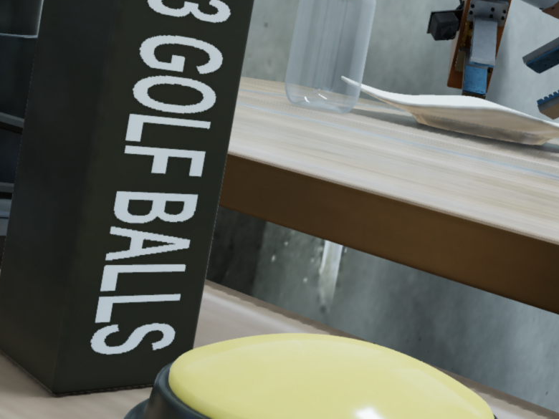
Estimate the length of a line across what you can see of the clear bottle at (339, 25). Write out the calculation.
Physical size ~ 6.2 cm
Opposite edges: (296, 18), (371, 31)
Size in pixels = sqrt((371 - 296)**2 + (31 - 18)**2) = 76 px
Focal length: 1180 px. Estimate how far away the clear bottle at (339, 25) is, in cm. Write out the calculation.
Distance = focal length * physical size / size in pixels = 1180 * 6.2 / 76 = 96.3 cm
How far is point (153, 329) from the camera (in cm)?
33.0
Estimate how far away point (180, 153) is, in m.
0.325
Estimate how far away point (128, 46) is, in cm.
30.6
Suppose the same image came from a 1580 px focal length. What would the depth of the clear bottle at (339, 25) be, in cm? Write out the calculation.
Distance = focal length * physical size / size in pixels = 1580 * 6.2 / 76 = 128.9 cm
